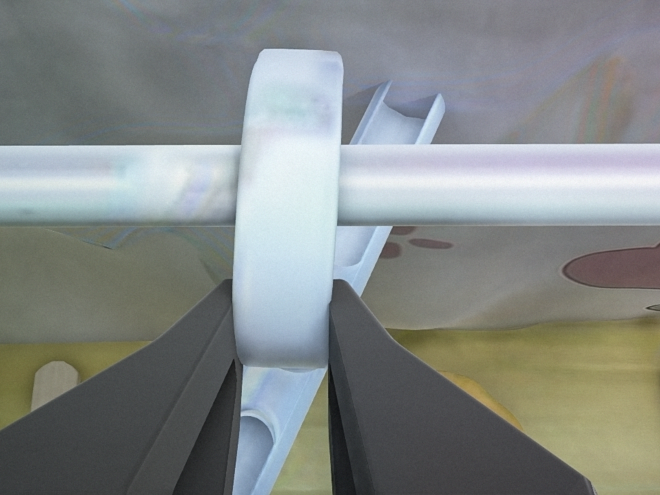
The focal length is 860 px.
Please give distance of the point at (629, 406) from the point at (496, 491). [cm] Use a full sentence. A string stretched from the point at (629, 406) to the point at (496, 491) would measure 54.2 centimetres.
Calculate the distance from the point at (257, 355) to the point at (634, 465). [cm] Use a full sentence. The distance of the point at (257, 355) from the point at (634, 465) is about 48.5 centimetres.
Am I right that the point at (320, 372) is closer to the camera than the point at (634, 465), or not? Write 1 for yes and 0 for no. 1
